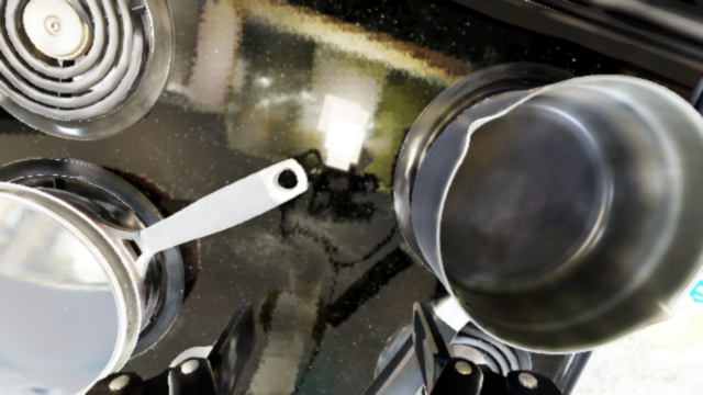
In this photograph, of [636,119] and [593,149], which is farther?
[593,149]

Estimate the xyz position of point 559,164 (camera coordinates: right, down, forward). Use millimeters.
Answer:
(203, -33, 288)

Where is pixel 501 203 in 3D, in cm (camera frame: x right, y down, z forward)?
(14.9, 0.6, 29.5)

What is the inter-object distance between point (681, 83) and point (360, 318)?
407 mm

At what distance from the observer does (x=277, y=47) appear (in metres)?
0.276

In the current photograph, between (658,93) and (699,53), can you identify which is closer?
(658,93)

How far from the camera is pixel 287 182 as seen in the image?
0.991 ft

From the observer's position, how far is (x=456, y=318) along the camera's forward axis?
0.249m

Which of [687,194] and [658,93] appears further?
[687,194]

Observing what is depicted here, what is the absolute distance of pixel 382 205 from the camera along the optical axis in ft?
1.018

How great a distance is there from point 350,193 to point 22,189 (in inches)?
10.83

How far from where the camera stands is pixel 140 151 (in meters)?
0.291

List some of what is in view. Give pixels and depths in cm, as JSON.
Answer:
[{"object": "grey frying pan", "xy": [208, 209], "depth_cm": 21.5}, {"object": "stove burner coil", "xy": [58, 19], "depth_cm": 25.4}]

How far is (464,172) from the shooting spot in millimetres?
287

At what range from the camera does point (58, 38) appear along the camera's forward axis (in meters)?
0.255

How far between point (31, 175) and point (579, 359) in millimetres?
621

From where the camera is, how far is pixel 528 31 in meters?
0.279

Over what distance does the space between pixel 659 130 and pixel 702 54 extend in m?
0.143
